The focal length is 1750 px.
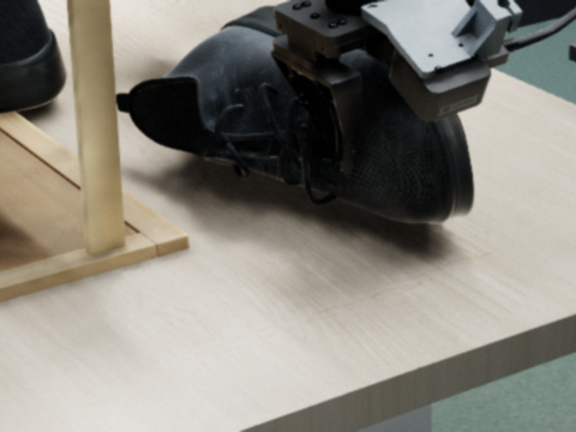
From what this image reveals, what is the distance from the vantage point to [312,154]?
1.085 m

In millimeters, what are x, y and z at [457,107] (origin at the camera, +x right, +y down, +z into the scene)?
(92, -59, 950)

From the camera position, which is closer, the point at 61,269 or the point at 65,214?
the point at 61,269

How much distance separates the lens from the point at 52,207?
3.638 ft

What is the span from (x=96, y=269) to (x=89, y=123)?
9.0 cm

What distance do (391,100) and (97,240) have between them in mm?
192

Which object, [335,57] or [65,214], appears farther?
[65,214]

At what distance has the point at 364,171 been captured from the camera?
3.385 ft

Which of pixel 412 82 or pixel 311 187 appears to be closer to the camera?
pixel 412 82

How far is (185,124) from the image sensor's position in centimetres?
118.3

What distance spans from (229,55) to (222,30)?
0.050m

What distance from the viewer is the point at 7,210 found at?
110.6 cm

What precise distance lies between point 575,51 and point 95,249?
472mm

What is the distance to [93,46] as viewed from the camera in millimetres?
986

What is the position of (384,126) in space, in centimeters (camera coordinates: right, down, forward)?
(5.6, -5.2, 101.4)

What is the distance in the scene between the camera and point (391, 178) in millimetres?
1008

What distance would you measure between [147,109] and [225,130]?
10.4cm

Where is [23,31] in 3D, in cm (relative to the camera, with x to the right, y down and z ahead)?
(-18.8, -13.1, 124.5)

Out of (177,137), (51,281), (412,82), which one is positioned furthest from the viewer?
(177,137)

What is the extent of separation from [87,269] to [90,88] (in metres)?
0.110

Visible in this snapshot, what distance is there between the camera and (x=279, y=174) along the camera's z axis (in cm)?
107.8

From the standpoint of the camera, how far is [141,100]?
1170 millimetres

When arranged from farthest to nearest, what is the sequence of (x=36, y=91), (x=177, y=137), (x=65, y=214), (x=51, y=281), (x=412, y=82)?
(x=36, y=91) → (x=177, y=137) → (x=65, y=214) → (x=51, y=281) → (x=412, y=82)
